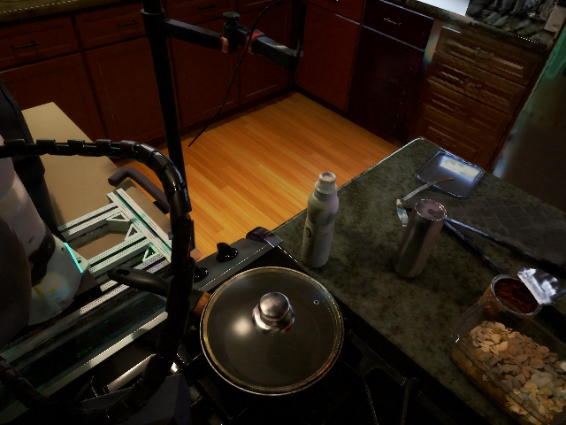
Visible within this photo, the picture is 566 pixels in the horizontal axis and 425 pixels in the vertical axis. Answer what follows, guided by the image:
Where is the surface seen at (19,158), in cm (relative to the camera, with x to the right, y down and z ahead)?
(-46.2, -9.4, 73.0)

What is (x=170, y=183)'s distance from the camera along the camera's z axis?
0.184 m

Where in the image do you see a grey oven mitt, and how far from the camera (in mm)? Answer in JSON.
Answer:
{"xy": [552, 241], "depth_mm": 830}

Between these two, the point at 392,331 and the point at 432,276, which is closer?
the point at 392,331

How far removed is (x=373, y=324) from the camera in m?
0.685

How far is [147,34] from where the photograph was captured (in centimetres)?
75.6

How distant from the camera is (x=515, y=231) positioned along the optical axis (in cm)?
84.3

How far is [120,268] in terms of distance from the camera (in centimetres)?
60.6

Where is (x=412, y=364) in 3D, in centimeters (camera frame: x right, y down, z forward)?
(20.6, 24.1, 63.8)

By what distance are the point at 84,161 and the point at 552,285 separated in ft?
3.658

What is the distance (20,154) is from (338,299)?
56.3 centimetres

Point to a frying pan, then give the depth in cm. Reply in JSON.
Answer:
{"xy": [200, 302], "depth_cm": 59.5}

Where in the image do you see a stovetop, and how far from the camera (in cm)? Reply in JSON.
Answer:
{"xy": [325, 412], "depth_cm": 55.5}

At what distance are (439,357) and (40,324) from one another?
2.232ft

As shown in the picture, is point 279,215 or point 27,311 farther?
point 279,215

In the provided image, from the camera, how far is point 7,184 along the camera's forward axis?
48.9 cm

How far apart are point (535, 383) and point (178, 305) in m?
0.626

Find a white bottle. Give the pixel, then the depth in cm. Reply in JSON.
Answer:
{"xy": [328, 209], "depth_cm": 65.8}

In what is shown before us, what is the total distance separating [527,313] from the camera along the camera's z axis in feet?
2.131

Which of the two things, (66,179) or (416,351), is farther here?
(66,179)

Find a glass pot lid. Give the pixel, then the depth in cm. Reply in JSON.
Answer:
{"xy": [267, 328], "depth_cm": 53.8}

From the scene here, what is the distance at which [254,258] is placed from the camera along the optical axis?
30.53 inches
